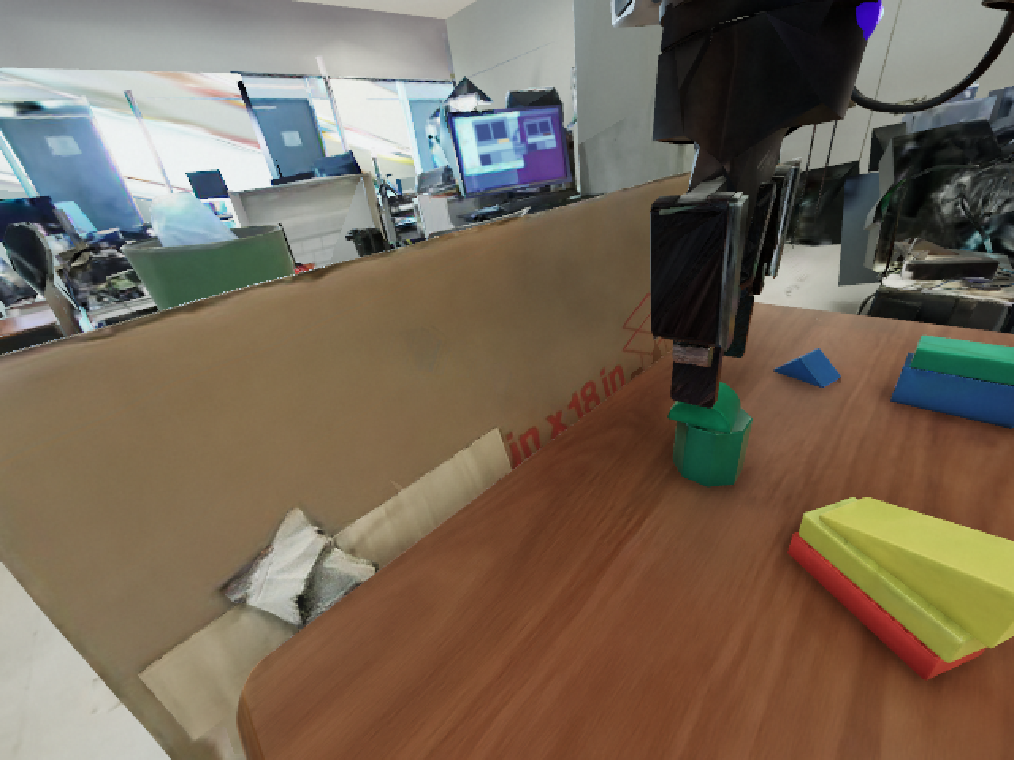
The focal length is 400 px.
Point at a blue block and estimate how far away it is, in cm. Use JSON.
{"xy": [824, 374], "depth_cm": 32.8}
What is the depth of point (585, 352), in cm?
35.5
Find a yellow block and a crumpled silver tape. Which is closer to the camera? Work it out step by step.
Yellow block: at (972, 561), depth ≈ 13.6 cm
Crumpled silver tape: at (290, 569), depth ≈ 20.4 cm
Comparison: 13.6 < 20.4
Answer: yellow block
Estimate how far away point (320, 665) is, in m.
0.180
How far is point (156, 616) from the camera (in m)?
0.177
